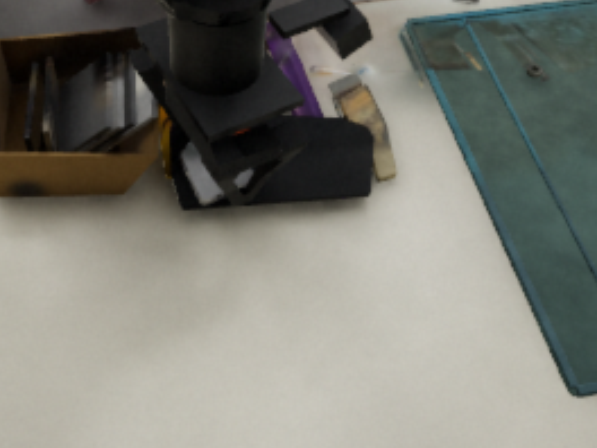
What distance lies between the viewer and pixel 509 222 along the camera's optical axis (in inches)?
22.92

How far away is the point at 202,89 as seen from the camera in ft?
1.507

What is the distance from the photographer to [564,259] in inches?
22.45

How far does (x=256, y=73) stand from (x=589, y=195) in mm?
282

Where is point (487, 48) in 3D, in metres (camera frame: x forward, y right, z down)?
(0.679, 0.155, -0.147)

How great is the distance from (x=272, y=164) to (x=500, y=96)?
9.31 inches

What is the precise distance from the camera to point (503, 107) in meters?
0.644

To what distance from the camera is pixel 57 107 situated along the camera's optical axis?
587 millimetres

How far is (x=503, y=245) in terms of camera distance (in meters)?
0.573

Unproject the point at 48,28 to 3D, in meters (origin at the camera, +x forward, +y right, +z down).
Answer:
(1.825, -0.605, -0.472)

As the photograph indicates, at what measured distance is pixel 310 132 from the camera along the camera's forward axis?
0.593 m

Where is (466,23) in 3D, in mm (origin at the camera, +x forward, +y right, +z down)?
(691, 141, -171)

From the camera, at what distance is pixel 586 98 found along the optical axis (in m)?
0.659

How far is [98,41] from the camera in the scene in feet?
1.910
